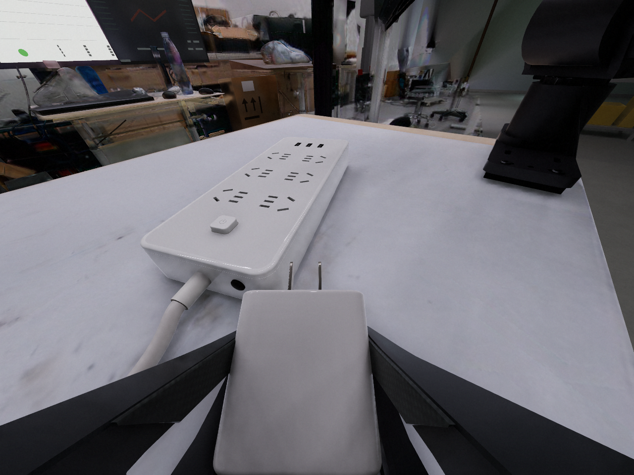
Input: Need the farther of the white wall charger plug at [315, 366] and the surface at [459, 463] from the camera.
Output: the white wall charger plug at [315, 366]
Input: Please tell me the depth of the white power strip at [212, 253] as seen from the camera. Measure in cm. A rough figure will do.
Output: ~10cm
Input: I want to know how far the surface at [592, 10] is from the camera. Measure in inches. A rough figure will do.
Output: ~6in
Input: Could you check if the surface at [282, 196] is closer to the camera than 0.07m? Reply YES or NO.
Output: NO
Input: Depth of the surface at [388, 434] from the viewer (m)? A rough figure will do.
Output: ~0.06m
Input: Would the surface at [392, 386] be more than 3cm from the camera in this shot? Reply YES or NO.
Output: YES
